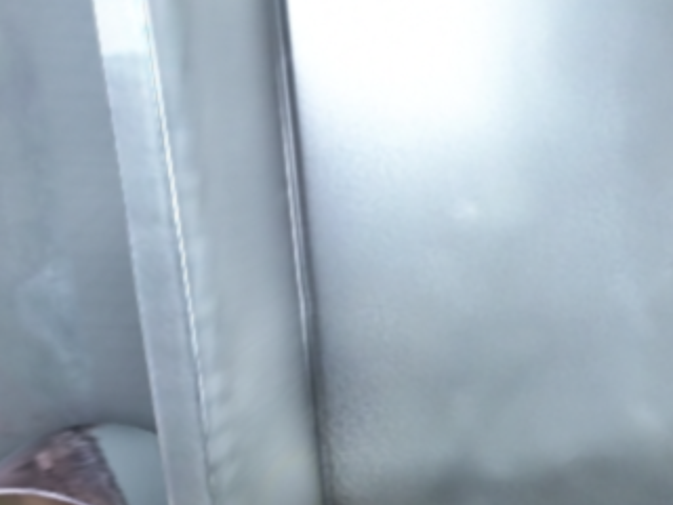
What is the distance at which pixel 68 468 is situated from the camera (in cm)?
18.2

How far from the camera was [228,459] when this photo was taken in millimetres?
152

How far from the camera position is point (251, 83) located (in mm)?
153

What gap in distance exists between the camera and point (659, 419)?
0.16 metres

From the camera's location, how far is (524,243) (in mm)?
157
